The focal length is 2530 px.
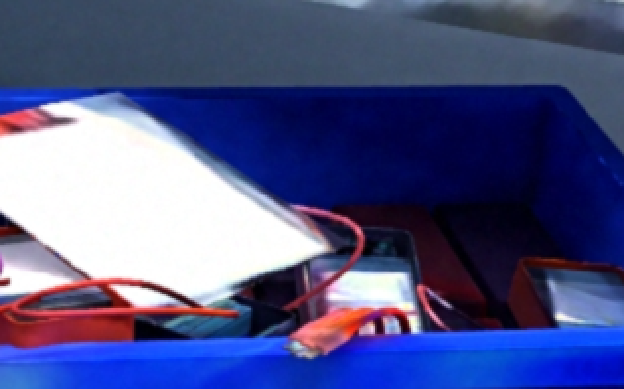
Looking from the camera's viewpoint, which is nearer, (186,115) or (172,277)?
(172,277)

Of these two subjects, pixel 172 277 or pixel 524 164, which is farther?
pixel 524 164

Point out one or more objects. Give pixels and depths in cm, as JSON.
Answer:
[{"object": "white sheet", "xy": [170, 214], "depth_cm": 139.6}]

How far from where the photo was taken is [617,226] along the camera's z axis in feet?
4.963

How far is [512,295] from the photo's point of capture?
1.464m

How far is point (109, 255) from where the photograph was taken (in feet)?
4.376

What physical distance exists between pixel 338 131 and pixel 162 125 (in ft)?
0.541

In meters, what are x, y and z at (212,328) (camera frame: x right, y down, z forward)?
(-0.052, 0.070, 1.315)

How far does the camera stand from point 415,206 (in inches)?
64.21

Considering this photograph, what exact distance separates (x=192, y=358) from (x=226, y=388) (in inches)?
0.99

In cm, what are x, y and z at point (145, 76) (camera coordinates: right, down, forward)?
(-21.9, -15.5, 331.3)

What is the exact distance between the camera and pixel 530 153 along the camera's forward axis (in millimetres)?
1650

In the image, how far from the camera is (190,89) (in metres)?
1.594

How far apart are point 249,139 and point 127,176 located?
0.650ft

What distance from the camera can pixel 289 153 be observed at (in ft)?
5.288

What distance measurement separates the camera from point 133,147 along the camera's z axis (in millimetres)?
1450

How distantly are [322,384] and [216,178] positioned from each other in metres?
0.211

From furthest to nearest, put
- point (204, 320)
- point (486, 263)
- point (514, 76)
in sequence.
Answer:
point (514, 76), point (486, 263), point (204, 320)
